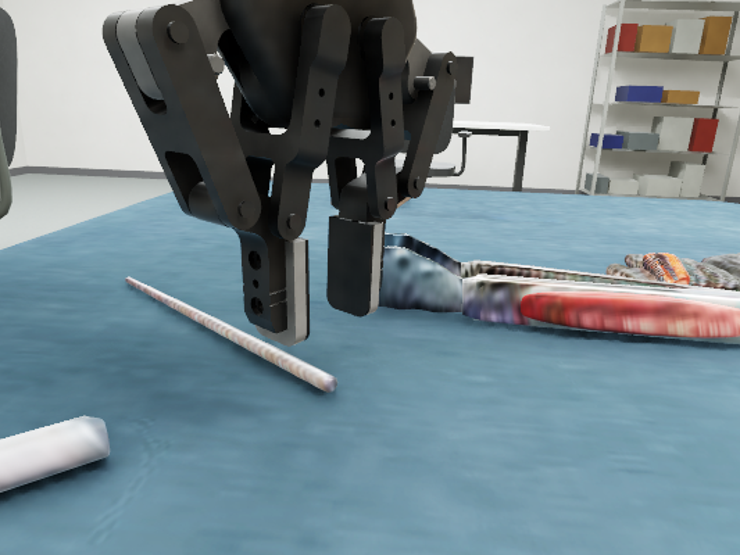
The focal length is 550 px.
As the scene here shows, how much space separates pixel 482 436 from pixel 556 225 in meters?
0.40

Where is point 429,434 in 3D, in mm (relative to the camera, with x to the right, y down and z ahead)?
(21, 55, 191)

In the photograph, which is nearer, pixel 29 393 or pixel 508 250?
pixel 29 393

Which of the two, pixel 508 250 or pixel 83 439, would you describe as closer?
pixel 83 439

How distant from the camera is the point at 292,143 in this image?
6.36 inches

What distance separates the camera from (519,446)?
187mm

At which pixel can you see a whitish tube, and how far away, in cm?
[78, 436], 16.2 cm

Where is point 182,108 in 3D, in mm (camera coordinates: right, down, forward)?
(-46, -41, 135)

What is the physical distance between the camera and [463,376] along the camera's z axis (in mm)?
233

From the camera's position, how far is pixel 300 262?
0.18m

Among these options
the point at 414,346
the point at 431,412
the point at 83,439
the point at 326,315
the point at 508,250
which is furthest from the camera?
the point at 508,250

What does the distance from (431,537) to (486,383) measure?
92 mm

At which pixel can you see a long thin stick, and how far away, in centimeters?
(208,322), 26.9 centimeters

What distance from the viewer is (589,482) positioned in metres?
0.17

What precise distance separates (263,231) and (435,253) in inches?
6.85

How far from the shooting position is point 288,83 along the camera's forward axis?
15.9cm

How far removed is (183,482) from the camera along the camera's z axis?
0.16 m

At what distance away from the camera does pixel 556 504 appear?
0.16m

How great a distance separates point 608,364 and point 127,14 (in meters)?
0.23
